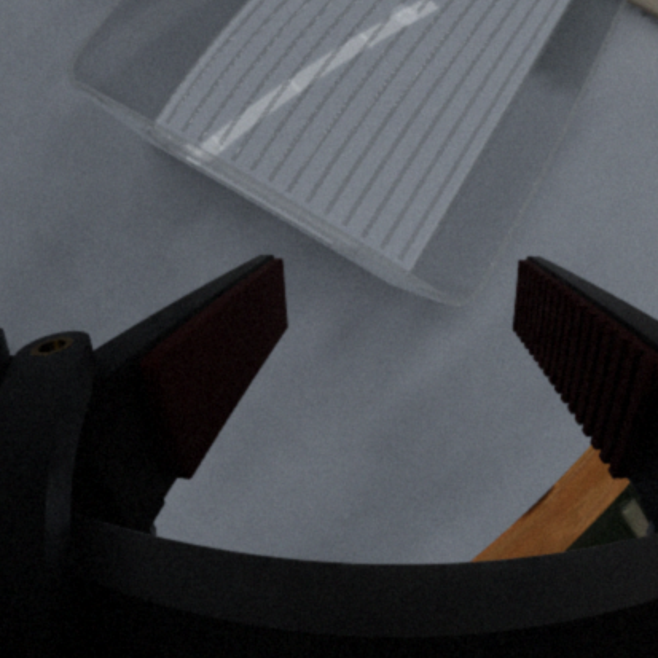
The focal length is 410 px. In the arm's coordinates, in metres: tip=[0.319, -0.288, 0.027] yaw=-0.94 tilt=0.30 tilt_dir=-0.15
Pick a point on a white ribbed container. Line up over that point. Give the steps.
White ribbed container: at (362, 16)
Where the gripper would land: (365, 279)
Offset right in the image ≈ -0.003 m
Offset up in the image ≈ 0.136 m
Image right, in the arm's axes = (cos(yaw), sin(yaw)) = (cos(-0.94), sin(-0.94)) = (0.590, -0.808)
Image up, in the arm's axes = (-sin(yaw), cos(yaw)) = (0.808, 0.590)
Move = offset right × image right + offset up × image up = -0.003 × (0.590, -0.808) + 0.136 × (0.808, 0.590) = (0.108, 0.083) m
Target = tip + move = (0.319, -0.288) + (0.108, 0.083) = (0.427, -0.205) m
Distance to move = √(0.108² + 0.083²) = 0.136 m
Lined up before moving (within 0.02 m)? 0.136 ≥ 0.02, so no
